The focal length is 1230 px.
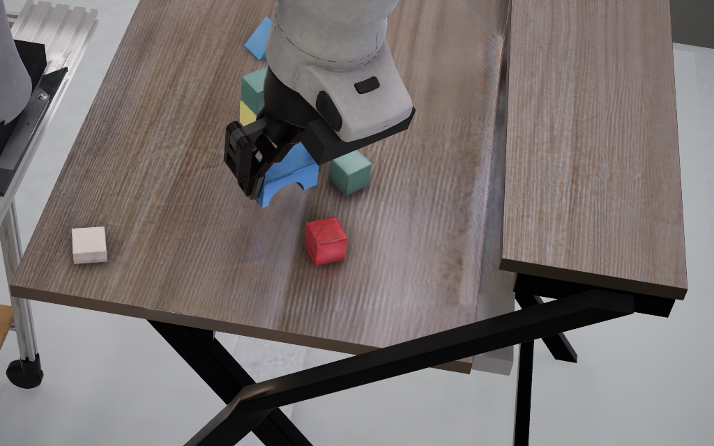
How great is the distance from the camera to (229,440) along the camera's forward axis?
1146mm

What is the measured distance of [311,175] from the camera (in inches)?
44.34

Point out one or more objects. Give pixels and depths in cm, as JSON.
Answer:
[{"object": "red cube", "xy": [323, 235], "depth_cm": 109.4}, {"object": "cream block", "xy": [84, 247], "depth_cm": 107.9}]

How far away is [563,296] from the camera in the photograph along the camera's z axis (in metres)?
0.974

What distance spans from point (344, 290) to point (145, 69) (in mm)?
357

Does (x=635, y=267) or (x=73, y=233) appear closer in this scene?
(x=635, y=267)

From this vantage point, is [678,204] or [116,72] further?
[116,72]

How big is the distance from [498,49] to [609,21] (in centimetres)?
19.3

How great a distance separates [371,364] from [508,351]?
117mm

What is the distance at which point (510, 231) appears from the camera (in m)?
0.975

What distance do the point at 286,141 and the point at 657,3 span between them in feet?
1.381

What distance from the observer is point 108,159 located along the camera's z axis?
3.876ft

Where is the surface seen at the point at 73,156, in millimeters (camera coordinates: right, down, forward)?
(-272, -64, 1180)

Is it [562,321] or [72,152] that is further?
[72,152]

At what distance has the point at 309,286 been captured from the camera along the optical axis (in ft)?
3.583

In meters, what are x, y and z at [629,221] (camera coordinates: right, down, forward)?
(0.221, -0.001, 0.996)

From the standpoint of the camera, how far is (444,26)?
137.7cm

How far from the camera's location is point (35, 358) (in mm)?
1801
